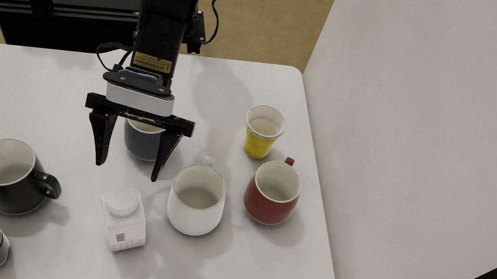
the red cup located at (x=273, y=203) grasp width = 8.6 cm
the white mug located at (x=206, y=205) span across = 8.4 cm
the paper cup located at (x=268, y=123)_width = 7.3 cm
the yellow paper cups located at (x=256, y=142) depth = 76.9 cm
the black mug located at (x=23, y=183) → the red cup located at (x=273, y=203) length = 37.4 cm
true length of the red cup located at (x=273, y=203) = 12.5 cm
